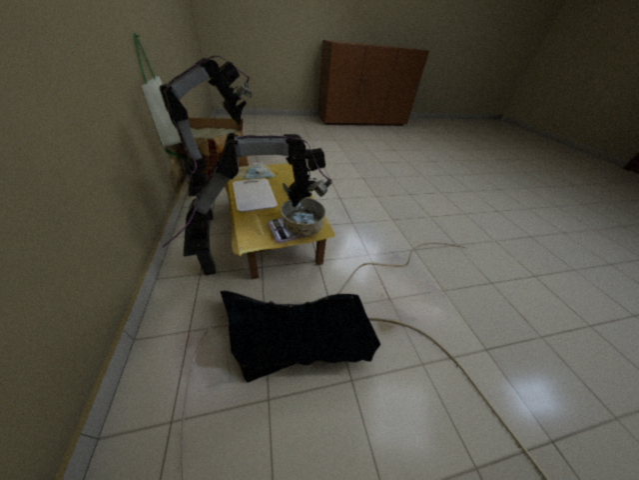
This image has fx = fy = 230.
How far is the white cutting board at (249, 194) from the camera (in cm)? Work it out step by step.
Physical size: about 20.4 cm
Endpoints: (234, 197), (272, 192)
Size in pixels = sqrt((272 - 234)^2 + (197 - 192)^2) = 38 px
Distance from the camera = focal length * physical size / size in pixels = 230 * 20.4 / 38 = 123.5 cm
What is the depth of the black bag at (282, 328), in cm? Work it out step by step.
Physical size: about 52.9 cm
Endpoints: (229, 337), (366, 314)
Size in pixels = sqrt((366 - 229)^2 + (337 - 314)^2) = 139 px
Distance from the camera = focal length * physical size / size in pixels = 230 * 52.9 / 139 = 87.5 cm
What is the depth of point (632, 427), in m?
0.81
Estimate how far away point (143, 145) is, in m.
1.14
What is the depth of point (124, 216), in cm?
93.7
